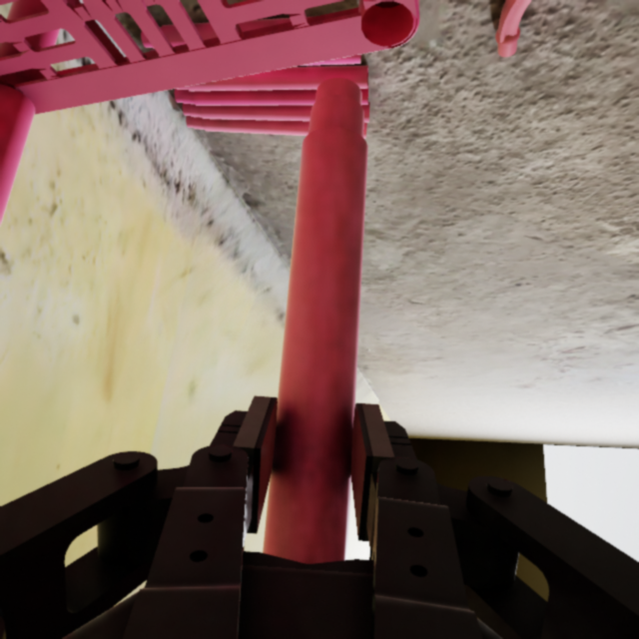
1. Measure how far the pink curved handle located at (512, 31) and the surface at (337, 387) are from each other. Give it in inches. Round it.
It's about 21 in.
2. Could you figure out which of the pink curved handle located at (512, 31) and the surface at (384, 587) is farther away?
Farther: the pink curved handle located at (512, 31)
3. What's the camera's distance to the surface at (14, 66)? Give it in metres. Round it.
It's about 0.25 m away.
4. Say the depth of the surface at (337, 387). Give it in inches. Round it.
I'd estimate 6 in.
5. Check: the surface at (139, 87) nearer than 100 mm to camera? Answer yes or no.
no
